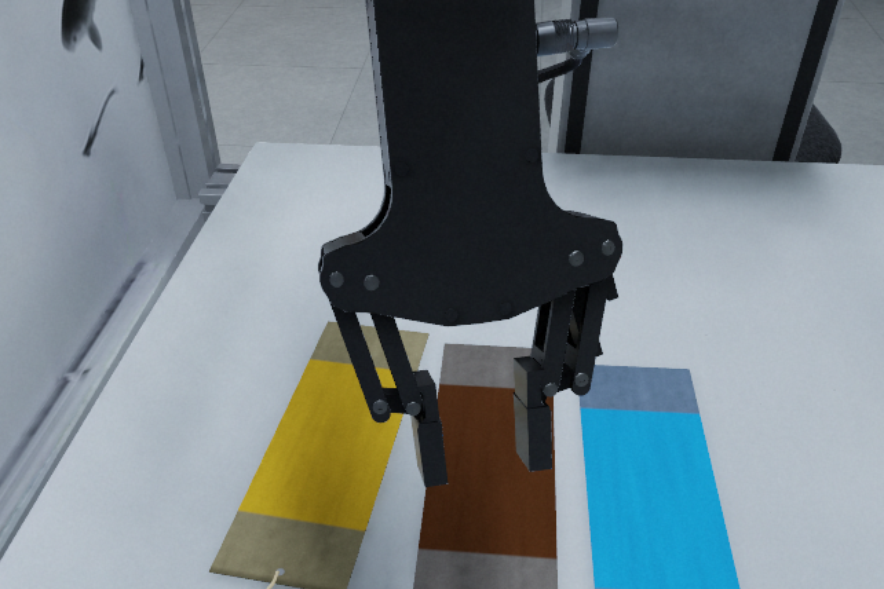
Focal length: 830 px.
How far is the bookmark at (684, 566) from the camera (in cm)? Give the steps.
Real size ≈ 7.4 cm
Edge pixels: (595, 587), (732, 555)
Apparent size = sqrt((732 - 595)^2 + (587 - 555)^2) = 141 px
Depth = focal length * real size / apparent size = 830 * 7.4 / 141 = 43.6 cm
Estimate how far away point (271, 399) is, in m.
0.513
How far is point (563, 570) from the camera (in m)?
0.417
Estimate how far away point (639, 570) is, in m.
0.414
